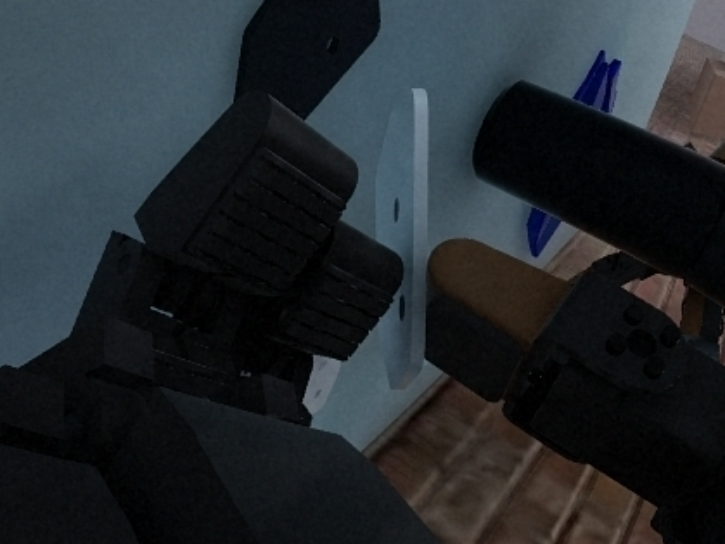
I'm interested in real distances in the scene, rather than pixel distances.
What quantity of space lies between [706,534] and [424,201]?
9.6 cm

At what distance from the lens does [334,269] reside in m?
0.118

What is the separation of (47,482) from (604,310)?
105 mm

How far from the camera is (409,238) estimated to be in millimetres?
136

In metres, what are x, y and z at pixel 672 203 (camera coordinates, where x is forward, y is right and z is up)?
(0.313, 0.165, 0.033)

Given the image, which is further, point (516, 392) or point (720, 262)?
point (720, 262)

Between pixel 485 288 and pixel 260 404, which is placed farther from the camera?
pixel 485 288

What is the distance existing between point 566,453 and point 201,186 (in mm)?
95

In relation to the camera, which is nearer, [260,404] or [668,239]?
[260,404]

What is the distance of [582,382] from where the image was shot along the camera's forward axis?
11.3cm

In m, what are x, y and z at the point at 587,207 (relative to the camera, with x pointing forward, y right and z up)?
(0.342, 0.126, 0.034)

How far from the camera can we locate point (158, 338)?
10.2 centimetres

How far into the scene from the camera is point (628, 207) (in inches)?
12.84

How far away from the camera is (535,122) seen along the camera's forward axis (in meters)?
0.348

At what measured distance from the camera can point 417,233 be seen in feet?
0.432

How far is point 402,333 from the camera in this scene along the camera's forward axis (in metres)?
0.141

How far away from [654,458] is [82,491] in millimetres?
109

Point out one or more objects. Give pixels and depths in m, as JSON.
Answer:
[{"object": "black bottle", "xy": [540, 132], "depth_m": 0.346}]
